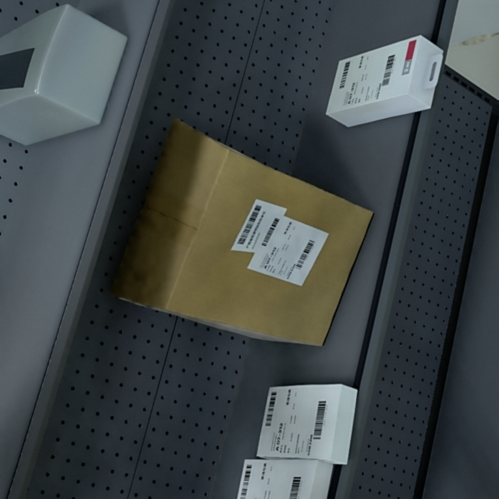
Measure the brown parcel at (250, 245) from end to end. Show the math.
Actual span ≈ 32.4 cm
Edge pixels: (142, 206), (348, 281)
Span in the image = √((348 - 142)² + (281 - 206)²) = 219 px
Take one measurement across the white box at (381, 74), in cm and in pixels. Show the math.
Actual span ≈ 11.0 cm
Edge pixels: (375, 49), (393, 116)
Span in the image = √((393 - 375)² + (116 - 49)²) = 69 px
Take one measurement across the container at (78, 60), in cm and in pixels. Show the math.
Actual span ≈ 17.0 cm
Edge pixels: (63, 5), (63, 134)
Span in the image = 134 - 5 = 129 px
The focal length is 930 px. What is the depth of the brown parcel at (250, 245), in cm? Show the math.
Depth = focal length × actual span / span in the image = 930 × 32.4 / 219 = 137.6 cm
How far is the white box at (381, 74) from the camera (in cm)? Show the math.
Depth = focal length × actual span / span in the image = 930 × 11.0 / 69 = 148.3 cm
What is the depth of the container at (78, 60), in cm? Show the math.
Depth = focal length × actual span / span in the image = 930 × 17.0 / 129 = 122.6 cm
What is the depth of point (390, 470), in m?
1.734
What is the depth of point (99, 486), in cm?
138.0
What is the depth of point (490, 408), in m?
1.697
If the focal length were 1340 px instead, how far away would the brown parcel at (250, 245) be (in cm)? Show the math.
Depth = focal length × actual span / span in the image = 1340 × 32.4 / 219 = 198.2 cm
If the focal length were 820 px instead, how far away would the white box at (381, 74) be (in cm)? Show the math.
Depth = focal length × actual span / span in the image = 820 × 11.0 / 69 = 130.7 cm
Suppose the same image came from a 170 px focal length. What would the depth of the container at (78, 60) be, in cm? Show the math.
Depth = focal length × actual span / span in the image = 170 × 17.0 / 129 = 22.4 cm
